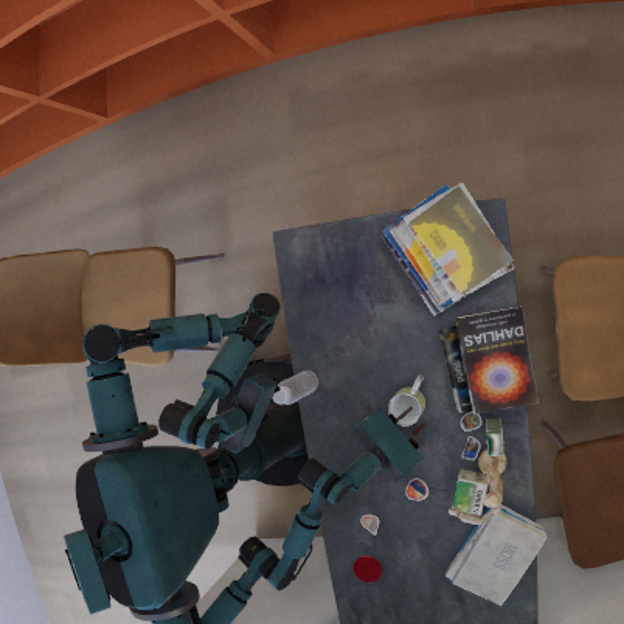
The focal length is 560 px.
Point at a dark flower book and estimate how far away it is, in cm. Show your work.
Position in the image: (502, 353)
Endpoints: (488, 312), (505, 408)
Apparent span = √((505 - 488)² + (408 - 312)²) = 97 px
Real span ≈ 23.0 cm
Distance from the camera = focal length · real span / apparent span = 560 · 23.0 / 97 = 132.8 cm
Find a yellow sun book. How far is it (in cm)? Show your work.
Position in the image: (457, 232)
Endpoints: (434, 204), (487, 277)
Apparent span = √((487 - 434)² + (277 - 204)²) = 90 px
Real span ≈ 20.0 cm
Distance from the camera = focal length · real span / apparent span = 560 · 20.0 / 90 = 124.4 cm
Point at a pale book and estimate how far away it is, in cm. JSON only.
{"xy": [495, 545], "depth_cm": 132.6}
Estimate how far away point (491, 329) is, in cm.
125.8
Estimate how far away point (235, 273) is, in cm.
222.5
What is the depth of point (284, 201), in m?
2.119
